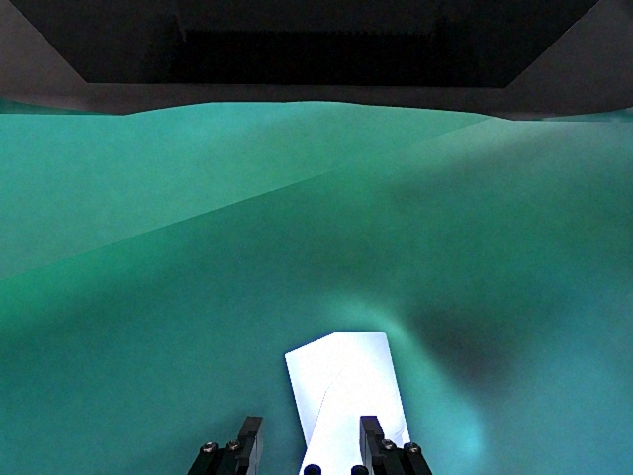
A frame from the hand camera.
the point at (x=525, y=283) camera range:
22.6 centimetres
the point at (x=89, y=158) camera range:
27.1 centimetres
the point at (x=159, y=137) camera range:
28.6 centimetres
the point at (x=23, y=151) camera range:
27.2 centimetres
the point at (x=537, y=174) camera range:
27.8 centimetres
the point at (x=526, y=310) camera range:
21.7 centimetres
